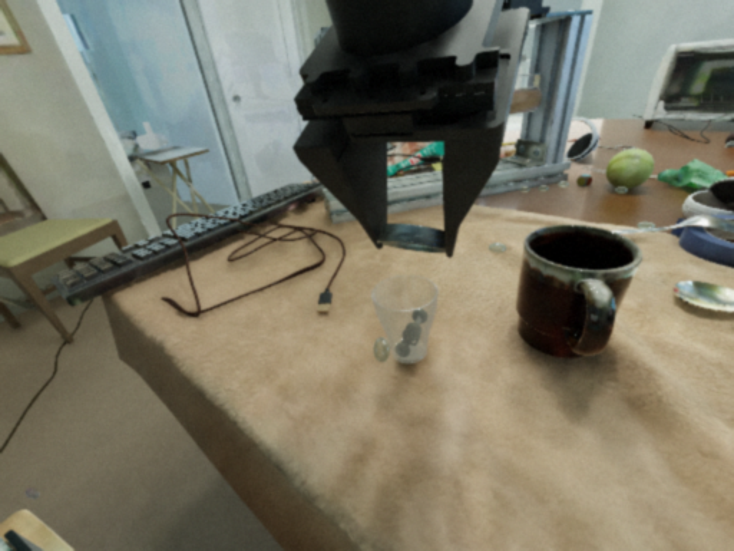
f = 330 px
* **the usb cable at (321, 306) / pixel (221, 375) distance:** 114 mm
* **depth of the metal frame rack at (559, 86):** 539 mm
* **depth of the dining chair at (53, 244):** 1437 mm
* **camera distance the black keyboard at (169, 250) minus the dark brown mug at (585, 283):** 259 mm
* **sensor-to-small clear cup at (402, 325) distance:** 237 mm
